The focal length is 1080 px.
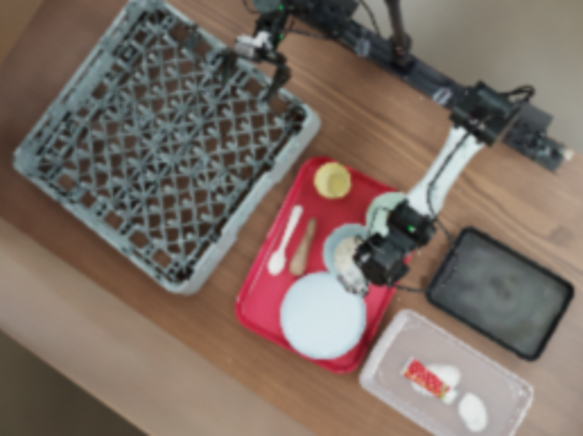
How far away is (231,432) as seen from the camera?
189.8 centimetres

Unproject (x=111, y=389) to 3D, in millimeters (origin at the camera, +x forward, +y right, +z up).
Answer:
(1695, -276, -264)

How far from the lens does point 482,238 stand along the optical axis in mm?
2308

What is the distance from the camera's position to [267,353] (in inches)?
93.29

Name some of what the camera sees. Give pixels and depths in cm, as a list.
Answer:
- clear plastic bin [500, 389]: 226.6 cm
- grey dishwasher rack [89, 82]: 244.7 cm
- pale blue plate [324, 312]: 234.5 cm
- black tray [529, 301]: 227.9 cm
- red tray [249, 312]: 237.7 cm

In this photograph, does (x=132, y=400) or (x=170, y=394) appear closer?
(x=132, y=400)

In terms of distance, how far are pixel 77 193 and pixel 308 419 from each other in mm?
719

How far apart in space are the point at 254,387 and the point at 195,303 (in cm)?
22.4

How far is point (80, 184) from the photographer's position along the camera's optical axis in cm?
245.7

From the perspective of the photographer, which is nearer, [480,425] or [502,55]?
[480,425]

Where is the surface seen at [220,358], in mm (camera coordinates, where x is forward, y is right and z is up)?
(2386, -154, -305)

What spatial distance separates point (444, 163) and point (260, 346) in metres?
0.694

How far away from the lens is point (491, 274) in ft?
7.540

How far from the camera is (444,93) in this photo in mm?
2336

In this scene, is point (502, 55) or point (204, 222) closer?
point (204, 222)

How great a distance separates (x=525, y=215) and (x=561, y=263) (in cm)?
12.5

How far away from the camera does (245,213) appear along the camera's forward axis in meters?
2.348

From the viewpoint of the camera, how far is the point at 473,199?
7.620 feet
